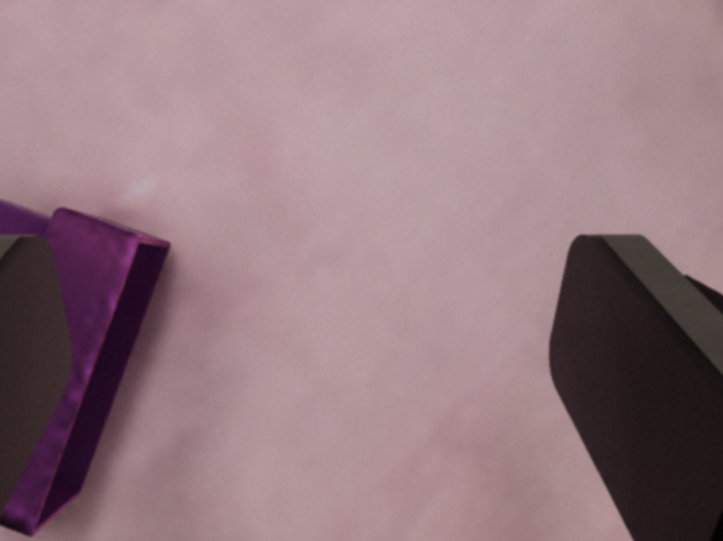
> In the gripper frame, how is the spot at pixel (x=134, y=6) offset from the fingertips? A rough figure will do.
Left: 4cm, up: 2cm, forward: 10cm.
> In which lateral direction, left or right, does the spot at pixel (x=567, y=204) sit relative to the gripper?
Right.
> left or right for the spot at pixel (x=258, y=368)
Left.
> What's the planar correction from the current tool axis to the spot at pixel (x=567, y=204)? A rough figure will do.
Right: 6cm, down: 2cm.
